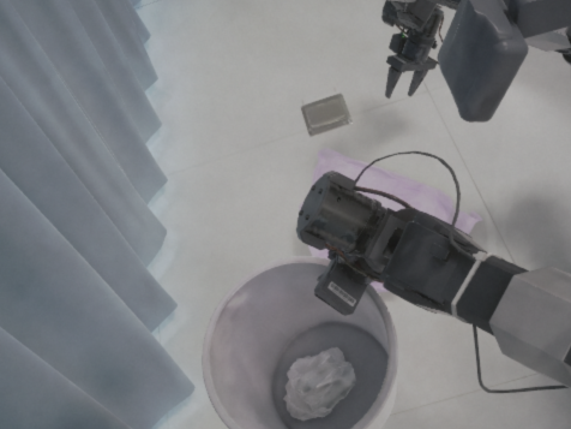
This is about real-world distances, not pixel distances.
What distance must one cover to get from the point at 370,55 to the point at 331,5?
27.6 centimetres

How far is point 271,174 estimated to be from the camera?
1.73 m

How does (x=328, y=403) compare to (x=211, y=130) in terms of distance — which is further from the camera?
(x=211, y=130)

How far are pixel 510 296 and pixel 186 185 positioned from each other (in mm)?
1356

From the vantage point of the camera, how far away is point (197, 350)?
148.9cm

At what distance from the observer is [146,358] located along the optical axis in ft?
4.04

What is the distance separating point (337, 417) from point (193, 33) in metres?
1.53

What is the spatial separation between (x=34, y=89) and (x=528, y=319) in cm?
99.6

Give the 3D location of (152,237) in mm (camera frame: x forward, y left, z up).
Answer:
(1602, 318, -55)

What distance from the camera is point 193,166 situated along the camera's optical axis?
1815 mm

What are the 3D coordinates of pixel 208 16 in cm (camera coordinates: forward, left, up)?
(218.8, 25.3, 64.8)

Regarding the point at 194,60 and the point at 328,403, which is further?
the point at 194,60

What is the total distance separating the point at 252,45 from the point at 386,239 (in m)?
1.54

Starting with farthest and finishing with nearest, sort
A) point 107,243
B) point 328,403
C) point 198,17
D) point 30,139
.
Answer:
point 198,17, point 107,243, point 30,139, point 328,403

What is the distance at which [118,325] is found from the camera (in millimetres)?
1129

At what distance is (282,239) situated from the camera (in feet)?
5.28

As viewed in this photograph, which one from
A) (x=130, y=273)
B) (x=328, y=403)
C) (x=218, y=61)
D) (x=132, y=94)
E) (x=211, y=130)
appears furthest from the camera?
(x=218, y=61)

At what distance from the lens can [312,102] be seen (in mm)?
1845

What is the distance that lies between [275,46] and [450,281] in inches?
62.42

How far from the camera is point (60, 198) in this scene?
1146 millimetres

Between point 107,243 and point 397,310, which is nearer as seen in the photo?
point 107,243

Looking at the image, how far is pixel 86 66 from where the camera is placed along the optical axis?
55.64 inches

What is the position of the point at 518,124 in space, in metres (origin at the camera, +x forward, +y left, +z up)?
(1.643, -0.568, 0.219)
